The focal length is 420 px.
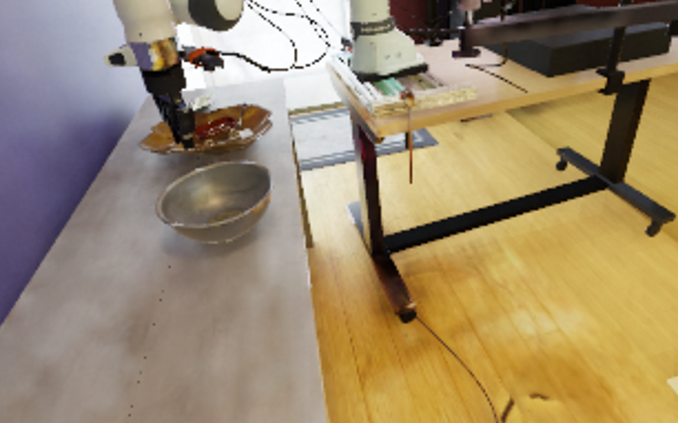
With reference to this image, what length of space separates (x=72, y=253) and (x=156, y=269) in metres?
0.180

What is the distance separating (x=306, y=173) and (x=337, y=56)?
3.360 ft

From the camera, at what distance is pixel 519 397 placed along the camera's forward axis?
1273mm

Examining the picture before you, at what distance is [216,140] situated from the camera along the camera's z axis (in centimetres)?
109.3

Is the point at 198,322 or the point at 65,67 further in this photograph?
the point at 65,67

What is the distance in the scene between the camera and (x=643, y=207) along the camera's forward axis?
1.612 meters

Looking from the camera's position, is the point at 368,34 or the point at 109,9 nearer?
the point at 368,34

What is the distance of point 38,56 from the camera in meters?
0.898

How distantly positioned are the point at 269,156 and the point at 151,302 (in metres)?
0.434

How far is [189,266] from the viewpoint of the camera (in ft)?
2.452

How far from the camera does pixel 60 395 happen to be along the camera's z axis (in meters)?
0.596

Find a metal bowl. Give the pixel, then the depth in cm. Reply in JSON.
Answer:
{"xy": [247, 191], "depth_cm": 84.8}

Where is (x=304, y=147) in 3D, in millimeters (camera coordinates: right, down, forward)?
(-179, -434, 2589)

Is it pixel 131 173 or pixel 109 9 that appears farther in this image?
pixel 109 9

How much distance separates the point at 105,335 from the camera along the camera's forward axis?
0.660m

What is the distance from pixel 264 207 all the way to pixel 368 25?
647 mm

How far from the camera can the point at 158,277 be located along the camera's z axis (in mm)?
737

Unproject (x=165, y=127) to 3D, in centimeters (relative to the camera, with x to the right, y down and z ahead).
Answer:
(-42.5, -23.2, 109.9)
